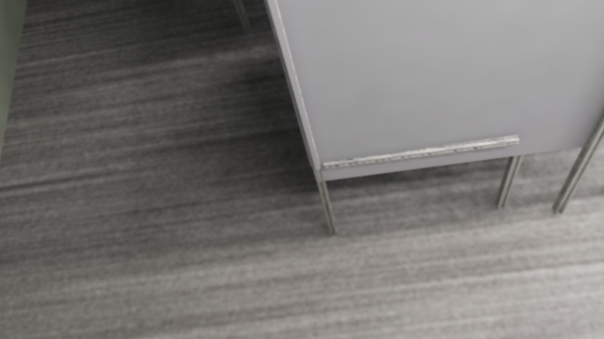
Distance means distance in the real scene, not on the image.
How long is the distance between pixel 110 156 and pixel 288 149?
97.6 centimetres

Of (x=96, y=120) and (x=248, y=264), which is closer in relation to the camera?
(x=248, y=264)

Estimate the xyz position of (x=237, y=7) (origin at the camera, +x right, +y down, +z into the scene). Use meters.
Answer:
(-0.361, -0.905, 3.461)

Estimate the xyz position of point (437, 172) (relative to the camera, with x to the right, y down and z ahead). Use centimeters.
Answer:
(66.2, 1.6, 301.1)

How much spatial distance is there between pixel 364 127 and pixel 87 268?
1711mm

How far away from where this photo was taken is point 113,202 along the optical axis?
3210 mm

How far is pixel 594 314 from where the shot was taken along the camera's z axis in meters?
2.603

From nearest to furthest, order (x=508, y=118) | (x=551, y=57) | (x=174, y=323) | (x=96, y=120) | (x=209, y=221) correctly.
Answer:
(x=551, y=57) → (x=508, y=118) → (x=174, y=323) → (x=209, y=221) → (x=96, y=120)

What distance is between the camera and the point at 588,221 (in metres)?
2.790

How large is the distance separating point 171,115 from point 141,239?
0.734 m

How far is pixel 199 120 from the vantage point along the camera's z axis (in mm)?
3364

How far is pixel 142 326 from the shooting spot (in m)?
2.878

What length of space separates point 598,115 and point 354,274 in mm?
1246

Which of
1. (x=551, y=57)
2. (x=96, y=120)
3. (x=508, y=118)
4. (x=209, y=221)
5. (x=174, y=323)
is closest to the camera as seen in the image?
(x=551, y=57)

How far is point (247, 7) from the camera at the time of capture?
12.102ft

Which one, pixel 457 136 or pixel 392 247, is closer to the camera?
pixel 457 136

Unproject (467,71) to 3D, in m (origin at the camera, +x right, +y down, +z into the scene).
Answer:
(0.499, -0.296, 1.869)

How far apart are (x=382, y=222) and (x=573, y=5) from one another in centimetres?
150.3

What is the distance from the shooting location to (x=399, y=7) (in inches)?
63.03

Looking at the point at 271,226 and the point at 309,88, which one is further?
the point at 271,226

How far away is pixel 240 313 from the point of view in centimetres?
283.5

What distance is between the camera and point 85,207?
322.2cm

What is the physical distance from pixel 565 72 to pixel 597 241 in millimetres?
1152
